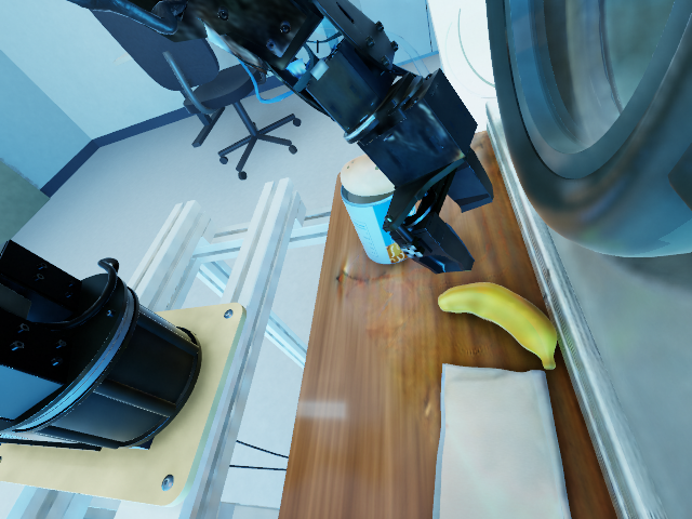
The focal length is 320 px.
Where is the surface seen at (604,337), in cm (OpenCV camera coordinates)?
(14.0, 4.2, 17.5)

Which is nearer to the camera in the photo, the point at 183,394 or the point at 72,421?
the point at 72,421

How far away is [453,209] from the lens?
0.348 metres

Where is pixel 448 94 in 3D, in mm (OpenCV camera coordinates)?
(52, -83, 163)

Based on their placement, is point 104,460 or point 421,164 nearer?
point 421,164

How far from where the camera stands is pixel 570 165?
14.1cm

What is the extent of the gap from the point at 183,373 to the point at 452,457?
19.2 centimetres

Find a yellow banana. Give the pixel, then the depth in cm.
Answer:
[533, 333], 22.1 cm

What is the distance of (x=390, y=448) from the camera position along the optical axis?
0.228m

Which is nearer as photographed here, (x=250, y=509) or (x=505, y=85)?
(x=505, y=85)

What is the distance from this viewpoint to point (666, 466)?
0.440 ft

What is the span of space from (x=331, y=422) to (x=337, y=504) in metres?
0.052

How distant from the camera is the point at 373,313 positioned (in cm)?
30.1

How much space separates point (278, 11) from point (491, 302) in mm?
222

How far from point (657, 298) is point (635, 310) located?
0.77 inches

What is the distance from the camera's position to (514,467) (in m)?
0.196

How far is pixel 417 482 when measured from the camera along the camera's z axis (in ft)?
0.692

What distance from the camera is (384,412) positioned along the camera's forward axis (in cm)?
24.4
